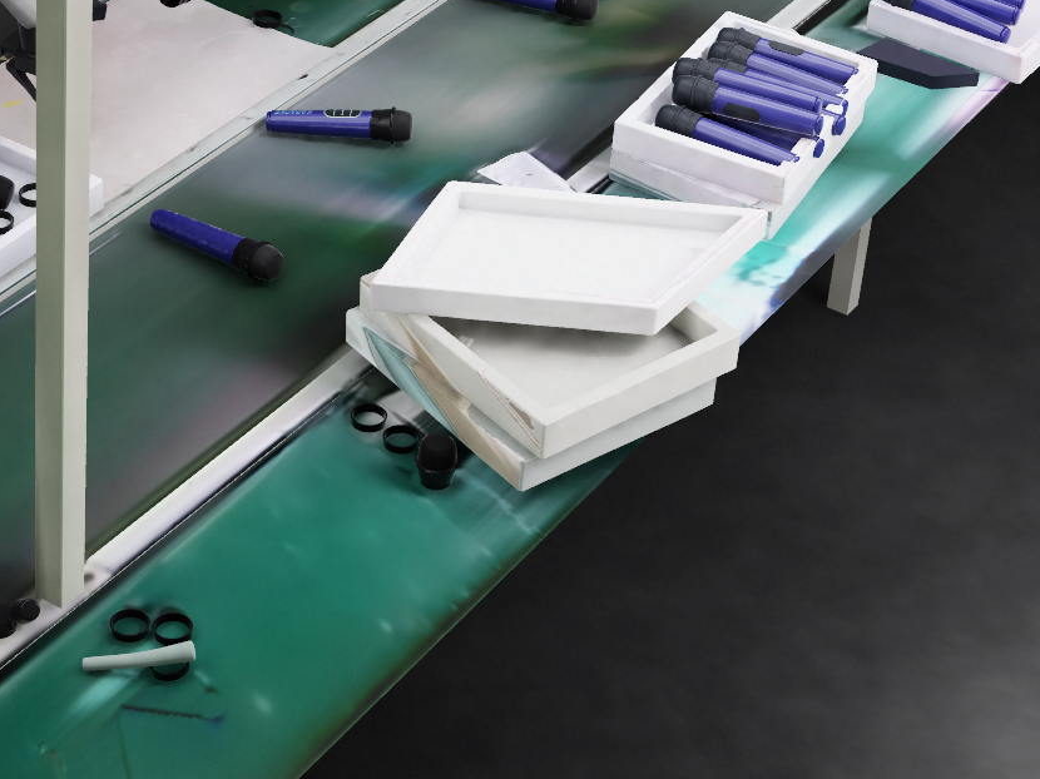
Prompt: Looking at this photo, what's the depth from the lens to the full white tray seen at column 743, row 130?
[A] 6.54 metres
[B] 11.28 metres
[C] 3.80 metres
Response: [C] 3.80 metres

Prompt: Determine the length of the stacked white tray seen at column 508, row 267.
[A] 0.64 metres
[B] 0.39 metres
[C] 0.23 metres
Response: [B] 0.39 metres

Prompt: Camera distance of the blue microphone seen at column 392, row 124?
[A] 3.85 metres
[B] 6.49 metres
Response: [A] 3.85 metres

